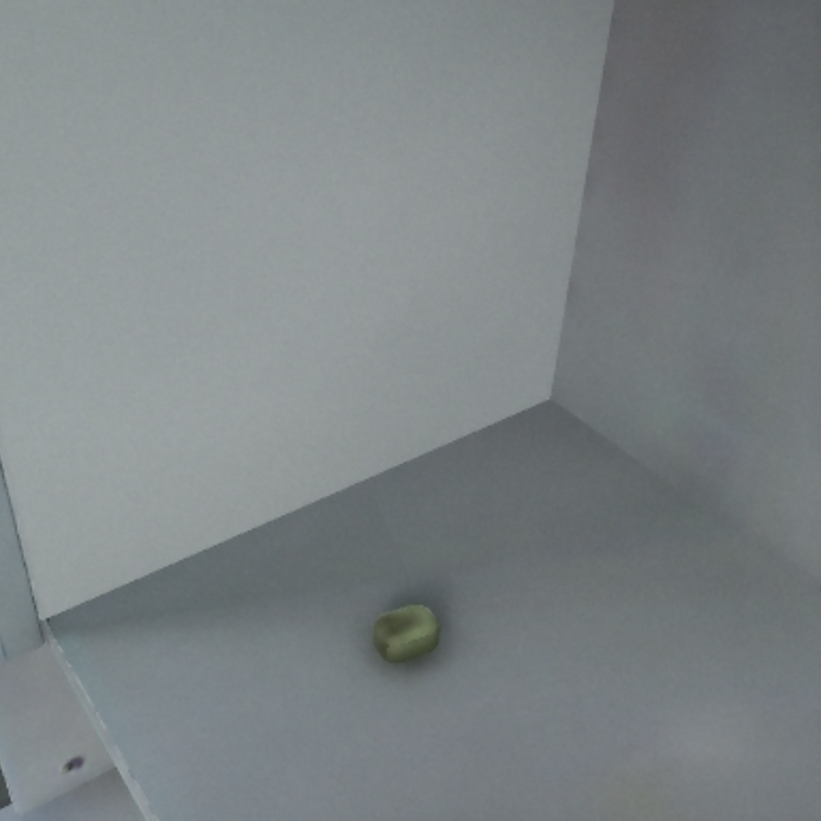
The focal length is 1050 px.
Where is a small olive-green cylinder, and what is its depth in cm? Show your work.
Location: (409, 629)
Opposite edges: (374, 644), (437, 623)
Span in the image = √((437 − 374)² + (644 − 623)²) = 66 px
Actual span ≈ 2.3 cm
Distance = focal length × actual span / span in the image = 1050 × 2.3 / 66 = 36.6 cm
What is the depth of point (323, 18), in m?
0.314
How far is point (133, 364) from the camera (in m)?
0.344
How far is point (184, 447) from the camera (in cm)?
37.5
